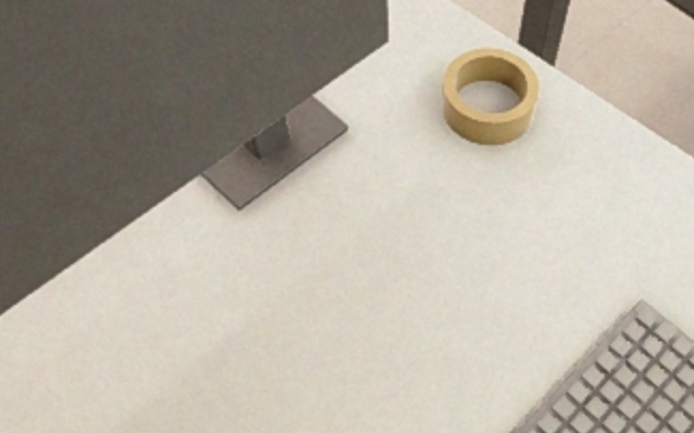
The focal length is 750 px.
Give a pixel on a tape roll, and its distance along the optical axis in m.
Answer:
(505,62), 0.749 m

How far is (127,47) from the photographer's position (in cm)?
51.2

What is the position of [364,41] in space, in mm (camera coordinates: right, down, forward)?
(19, -152, 680)

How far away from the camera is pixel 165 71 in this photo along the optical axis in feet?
1.792

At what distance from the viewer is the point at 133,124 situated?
1.830 ft

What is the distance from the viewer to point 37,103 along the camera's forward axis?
49.4 centimetres

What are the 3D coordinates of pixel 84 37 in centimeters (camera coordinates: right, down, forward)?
(-15.0, -10.4, 48.6)

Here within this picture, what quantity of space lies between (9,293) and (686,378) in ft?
1.714

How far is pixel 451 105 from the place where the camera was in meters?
0.721

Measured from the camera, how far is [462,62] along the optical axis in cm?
74.5

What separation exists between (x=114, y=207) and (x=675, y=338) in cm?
46.4

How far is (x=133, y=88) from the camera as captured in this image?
1.762 feet

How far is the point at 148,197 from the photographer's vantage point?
24.30 inches
